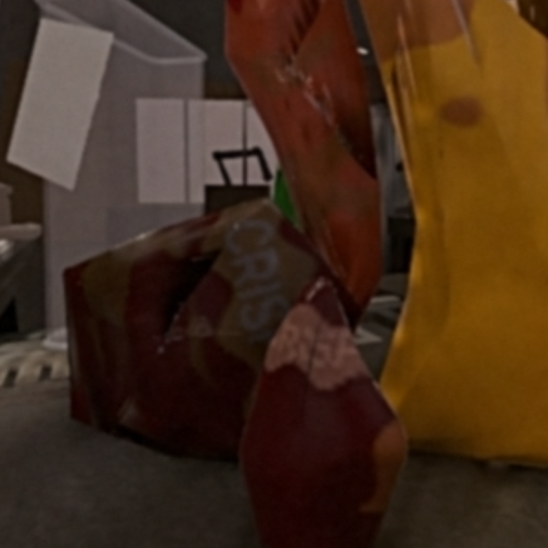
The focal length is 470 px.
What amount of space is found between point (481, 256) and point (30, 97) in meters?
0.19

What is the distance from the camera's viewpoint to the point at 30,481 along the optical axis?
137 millimetres

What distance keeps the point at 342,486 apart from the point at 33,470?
9.4 cm

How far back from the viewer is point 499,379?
123mm

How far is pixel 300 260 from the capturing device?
126 mm

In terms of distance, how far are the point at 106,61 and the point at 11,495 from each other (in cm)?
15.0

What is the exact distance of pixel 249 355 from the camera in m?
0.13

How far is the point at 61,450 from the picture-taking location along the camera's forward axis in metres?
0.15

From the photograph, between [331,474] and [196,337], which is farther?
[196,337]

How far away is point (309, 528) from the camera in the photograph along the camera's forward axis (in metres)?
0.09

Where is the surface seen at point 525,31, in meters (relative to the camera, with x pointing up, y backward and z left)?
(0.059, -0.102, -0.061)

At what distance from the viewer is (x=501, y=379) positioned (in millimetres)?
122

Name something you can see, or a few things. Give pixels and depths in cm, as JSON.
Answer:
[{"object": "small dark red packet", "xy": [329, 470], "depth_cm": 8.8}]

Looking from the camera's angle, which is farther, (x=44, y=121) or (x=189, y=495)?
(x=44, y=121)

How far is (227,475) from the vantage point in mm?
134

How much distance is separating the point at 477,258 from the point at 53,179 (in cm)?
17.0

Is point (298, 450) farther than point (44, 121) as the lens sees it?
No

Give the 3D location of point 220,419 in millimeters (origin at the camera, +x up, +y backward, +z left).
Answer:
(-38, -137, 13)
